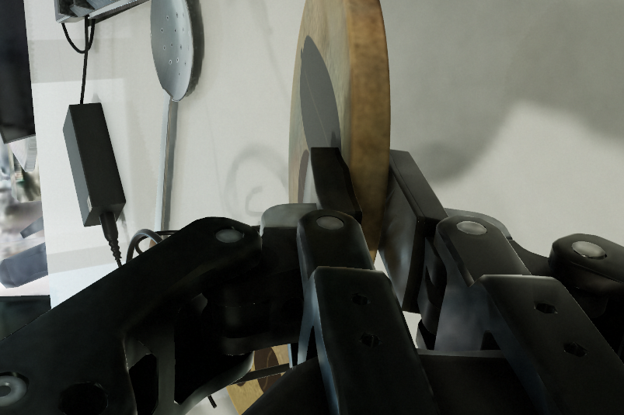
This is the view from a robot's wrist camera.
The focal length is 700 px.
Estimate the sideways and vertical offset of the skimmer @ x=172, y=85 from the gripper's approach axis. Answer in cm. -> Left: 7.1 cm, down: 6.8 cm
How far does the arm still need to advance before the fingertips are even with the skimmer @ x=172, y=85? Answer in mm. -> 312 mm
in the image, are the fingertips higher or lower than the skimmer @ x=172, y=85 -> Lower
